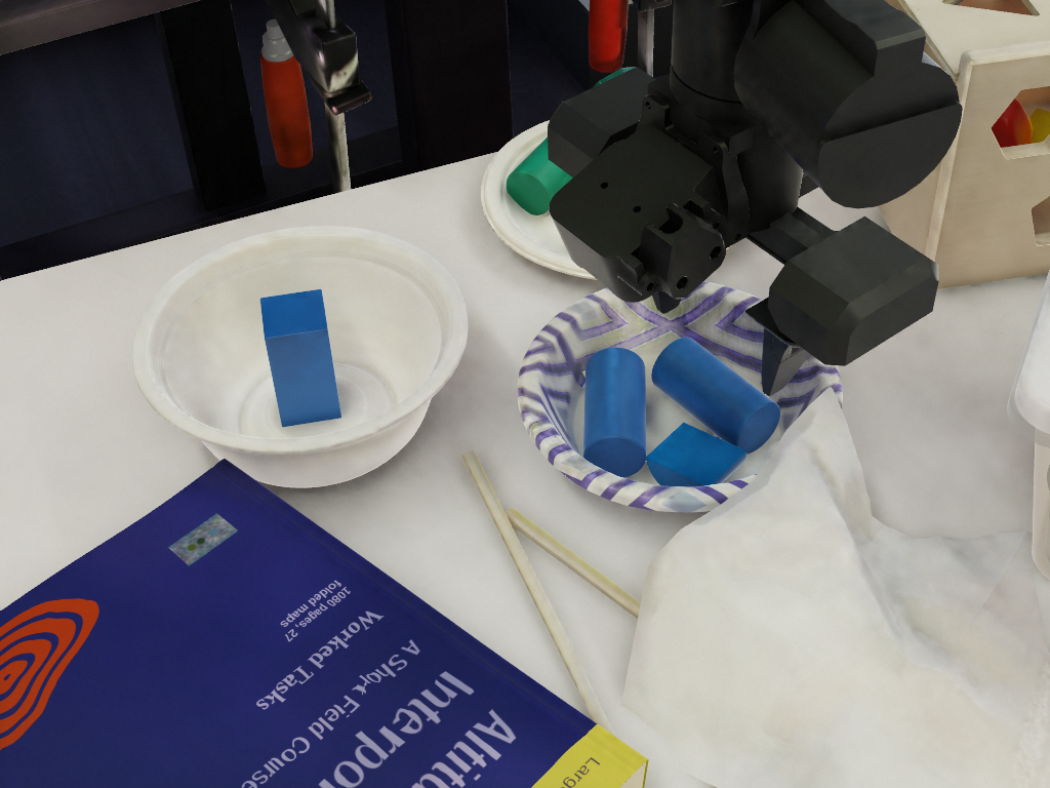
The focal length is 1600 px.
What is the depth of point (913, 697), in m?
0.64
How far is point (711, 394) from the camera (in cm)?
74.9
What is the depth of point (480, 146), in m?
1.07
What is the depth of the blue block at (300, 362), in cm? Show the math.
Real span ≈ 6.5 cm
Endpoints: (289, 293), (310, 422)
Span in pixels = sqrt((310 - 289)^2 + (422 - 293)^2) = 131 px
Distance = focal length * real span / span in pixels = 1600 * 6.5 / 131 = 79.4 cm
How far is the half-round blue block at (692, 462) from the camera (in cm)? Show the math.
Real span ≈ 3.7 cm
Endpoints: (657, 446), (726, 478)
Span in pixels = sqrt((726 - 657)^2 + (478 - 446)^2) = 76 px
Distance = focal length * real span / span in pixels = 1600 * 3.7 / 76 = 77.9 cm
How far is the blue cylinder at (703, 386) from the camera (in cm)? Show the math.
Real span ≈ 6.6 cm
Endpoints: (660, 353), (769, 437)
Span in pixels = sqrt((769 - 660)^2 + (437 - 353)^2) = 138 px
Distance = focal length * real span / span in pixels = 1600 * 6.6 / 138 = 76.5 cm
